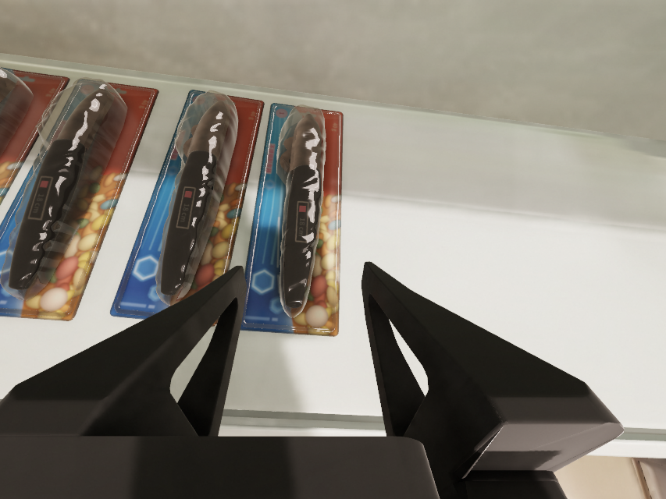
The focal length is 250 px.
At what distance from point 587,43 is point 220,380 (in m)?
0.363

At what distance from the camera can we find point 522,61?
0.246 m

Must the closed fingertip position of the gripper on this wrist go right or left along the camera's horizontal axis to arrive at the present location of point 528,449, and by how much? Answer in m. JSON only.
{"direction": "right", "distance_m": 0.047}

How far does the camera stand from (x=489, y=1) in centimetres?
20.3

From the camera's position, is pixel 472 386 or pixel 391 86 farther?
pixel 391 86

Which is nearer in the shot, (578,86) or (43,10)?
(43,10)

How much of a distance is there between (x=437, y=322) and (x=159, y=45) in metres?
0.318

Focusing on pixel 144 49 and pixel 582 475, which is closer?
pixel 144 49

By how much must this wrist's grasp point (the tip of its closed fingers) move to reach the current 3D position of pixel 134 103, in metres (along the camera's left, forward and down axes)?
(0.175, 0.104, -0.150)

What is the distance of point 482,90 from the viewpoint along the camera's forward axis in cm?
27.1

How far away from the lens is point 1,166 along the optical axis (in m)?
0.176

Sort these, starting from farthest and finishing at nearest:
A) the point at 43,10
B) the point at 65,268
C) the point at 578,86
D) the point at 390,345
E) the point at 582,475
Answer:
1. the point at 582,475
2. the point at 578,86
3. the point at 43,10
4. the point at 65,268
5. the point at 390,345

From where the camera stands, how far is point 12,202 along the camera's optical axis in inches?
6.63

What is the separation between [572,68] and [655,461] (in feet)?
5.959

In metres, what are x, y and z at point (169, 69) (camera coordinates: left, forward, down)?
(0.169, 0.237, -0.181)

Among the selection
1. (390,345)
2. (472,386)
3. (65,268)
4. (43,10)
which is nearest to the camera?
(472,386)

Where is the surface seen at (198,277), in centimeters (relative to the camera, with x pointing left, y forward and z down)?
(10.4, 17.9, 2.2)

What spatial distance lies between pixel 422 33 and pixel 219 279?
25.9cm

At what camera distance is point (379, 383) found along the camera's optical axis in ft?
0.310

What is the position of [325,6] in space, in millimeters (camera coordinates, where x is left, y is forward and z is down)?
(9, 199, -191)

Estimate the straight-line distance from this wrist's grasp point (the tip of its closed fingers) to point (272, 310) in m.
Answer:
0.082

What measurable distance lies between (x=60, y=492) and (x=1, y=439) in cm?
1.3

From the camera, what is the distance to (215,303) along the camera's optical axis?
7.9cm

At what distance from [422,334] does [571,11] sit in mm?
297

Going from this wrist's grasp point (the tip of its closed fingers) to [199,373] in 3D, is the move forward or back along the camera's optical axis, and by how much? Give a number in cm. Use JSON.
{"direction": "back", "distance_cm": 2.9}

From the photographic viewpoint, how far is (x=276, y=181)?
22.0 cm

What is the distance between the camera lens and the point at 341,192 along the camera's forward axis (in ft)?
0.752
